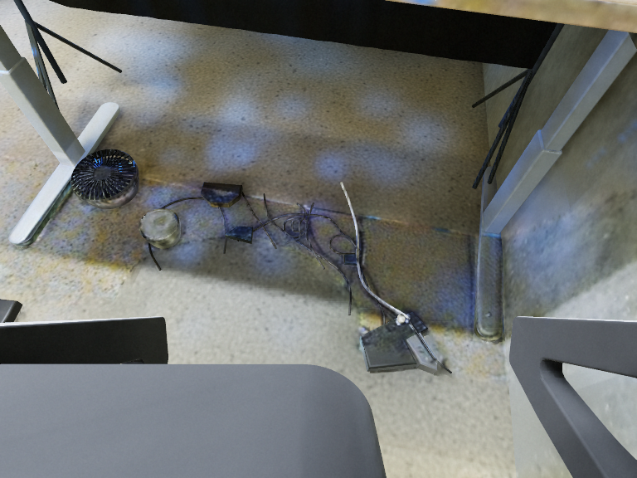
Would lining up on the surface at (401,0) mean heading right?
Yes.
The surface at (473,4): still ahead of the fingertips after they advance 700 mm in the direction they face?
No.
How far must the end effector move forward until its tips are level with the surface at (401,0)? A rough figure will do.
Around 31 cm.
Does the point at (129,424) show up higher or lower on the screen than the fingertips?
Lower.
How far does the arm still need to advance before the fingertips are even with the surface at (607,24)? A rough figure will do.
Around 29 cm.
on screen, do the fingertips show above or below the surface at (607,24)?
Below.
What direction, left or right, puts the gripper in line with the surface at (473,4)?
Right.
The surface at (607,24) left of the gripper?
No.
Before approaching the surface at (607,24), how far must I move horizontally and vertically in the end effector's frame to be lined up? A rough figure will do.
Right: 27 cm, then up: 18 cm.
